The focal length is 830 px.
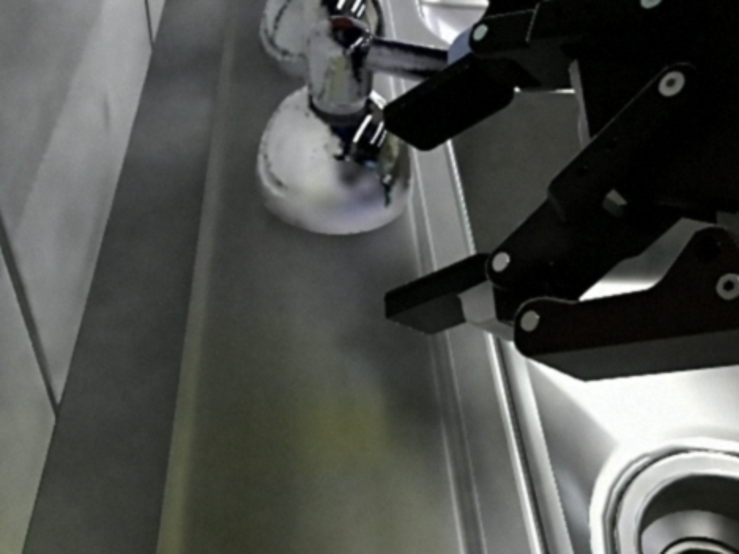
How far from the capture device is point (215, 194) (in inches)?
12.09

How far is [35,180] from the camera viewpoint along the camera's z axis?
21.3 cm

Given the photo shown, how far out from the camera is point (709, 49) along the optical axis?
18.3 centimetres

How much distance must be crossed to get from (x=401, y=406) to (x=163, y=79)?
0.666ft

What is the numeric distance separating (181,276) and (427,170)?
0.113 m

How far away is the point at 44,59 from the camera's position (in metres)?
0.220

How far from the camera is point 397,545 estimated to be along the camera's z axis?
0.209 metres

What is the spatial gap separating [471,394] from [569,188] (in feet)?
0.288

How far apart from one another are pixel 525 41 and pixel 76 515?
0.170 m

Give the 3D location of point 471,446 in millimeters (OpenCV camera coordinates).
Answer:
(30, 50, 243)

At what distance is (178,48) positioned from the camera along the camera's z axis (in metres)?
0.389

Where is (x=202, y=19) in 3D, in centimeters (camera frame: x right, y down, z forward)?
(-8.0, -12.6, 41.0)

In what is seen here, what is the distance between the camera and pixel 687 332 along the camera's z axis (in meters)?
0.164

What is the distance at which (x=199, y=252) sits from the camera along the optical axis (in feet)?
0.945
